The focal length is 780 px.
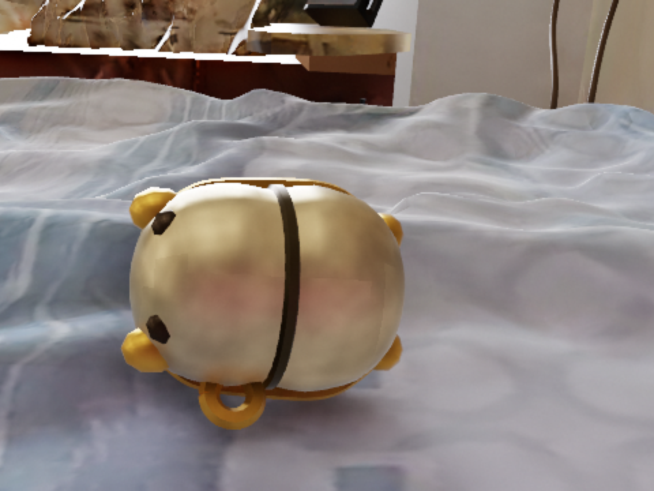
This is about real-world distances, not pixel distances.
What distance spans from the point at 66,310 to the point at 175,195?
0.04 metres

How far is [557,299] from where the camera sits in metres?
0.17

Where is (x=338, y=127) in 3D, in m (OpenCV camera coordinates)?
(0.005, -0.055, 0.366)

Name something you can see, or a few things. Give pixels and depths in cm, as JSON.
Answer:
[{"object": "gold animal figurine", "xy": [215, 284], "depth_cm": 11.3}]

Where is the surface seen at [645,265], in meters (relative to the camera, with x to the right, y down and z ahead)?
(0.071, 0.004, 0.178)

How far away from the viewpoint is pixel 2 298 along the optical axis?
0.502 ft

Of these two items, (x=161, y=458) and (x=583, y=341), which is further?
(x=583, y=341)

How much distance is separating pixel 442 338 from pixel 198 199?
0.06m

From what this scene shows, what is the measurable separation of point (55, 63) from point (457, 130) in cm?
39.3

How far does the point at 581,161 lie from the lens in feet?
1.16

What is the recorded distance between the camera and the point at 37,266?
159 mm

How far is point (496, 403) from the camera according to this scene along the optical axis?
13.7 cm

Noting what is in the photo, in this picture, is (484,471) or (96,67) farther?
(96,67)

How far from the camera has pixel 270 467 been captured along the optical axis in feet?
0.38

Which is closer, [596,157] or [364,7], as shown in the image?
[596,157]

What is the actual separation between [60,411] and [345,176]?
0.534ft

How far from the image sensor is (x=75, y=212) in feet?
0.57

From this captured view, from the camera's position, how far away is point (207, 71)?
25.12 inches
